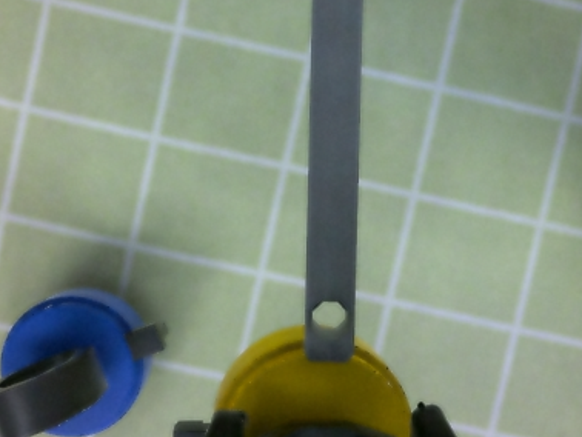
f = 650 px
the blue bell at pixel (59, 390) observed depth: 18cm.
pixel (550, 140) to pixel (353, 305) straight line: 15cm.
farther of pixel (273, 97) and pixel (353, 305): Pixel (273, 97).
